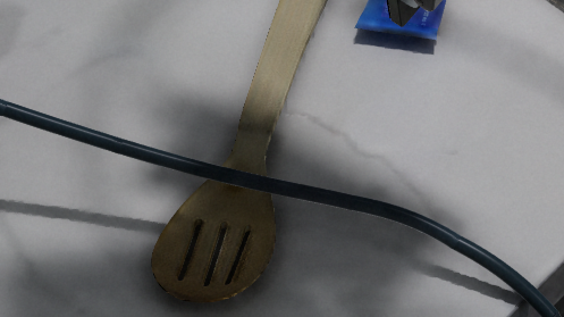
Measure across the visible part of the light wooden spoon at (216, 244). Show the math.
Actual span ≈ 6.1 cm
Edges: (162, 232), (270, 257)
Span in the image = √((270 − 162)² + (257 − 232)²) = 111 px
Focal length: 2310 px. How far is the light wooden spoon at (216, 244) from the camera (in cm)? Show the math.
Depth = focal length × actual span / span in the image = 2310 × 6.1 / 111 = 126.9 cm
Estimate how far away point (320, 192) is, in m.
1.218
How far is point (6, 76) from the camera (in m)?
1.332
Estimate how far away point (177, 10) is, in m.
1.383
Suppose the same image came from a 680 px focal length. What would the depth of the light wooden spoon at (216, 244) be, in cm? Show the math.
Depth = focal length × actual span / span in the image = 680 × 6.1 / 111 = 37.4 cm
